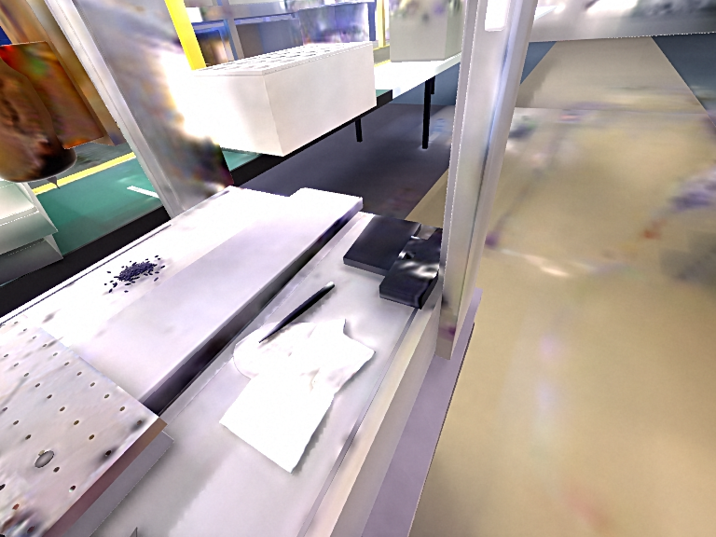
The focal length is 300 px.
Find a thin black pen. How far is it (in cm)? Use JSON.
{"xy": [304, 308], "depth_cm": 30.1}
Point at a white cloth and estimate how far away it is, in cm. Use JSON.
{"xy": [299, 375], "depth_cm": 24.9}
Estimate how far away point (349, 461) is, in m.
0.202
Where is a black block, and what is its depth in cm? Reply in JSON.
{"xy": [419, 269], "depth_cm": 31.4}
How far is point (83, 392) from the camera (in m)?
0.208
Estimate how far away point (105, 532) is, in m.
0.186
